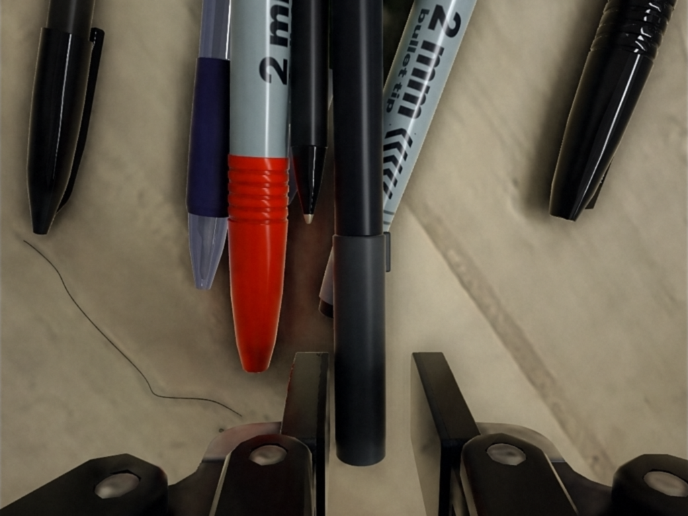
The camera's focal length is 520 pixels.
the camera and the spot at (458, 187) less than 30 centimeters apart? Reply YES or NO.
YES
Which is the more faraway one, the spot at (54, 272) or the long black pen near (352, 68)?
spot at (54, 272)
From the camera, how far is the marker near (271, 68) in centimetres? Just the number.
10.3
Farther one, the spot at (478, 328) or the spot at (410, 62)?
spot at (478, 328)
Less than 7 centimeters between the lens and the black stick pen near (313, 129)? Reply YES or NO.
NO
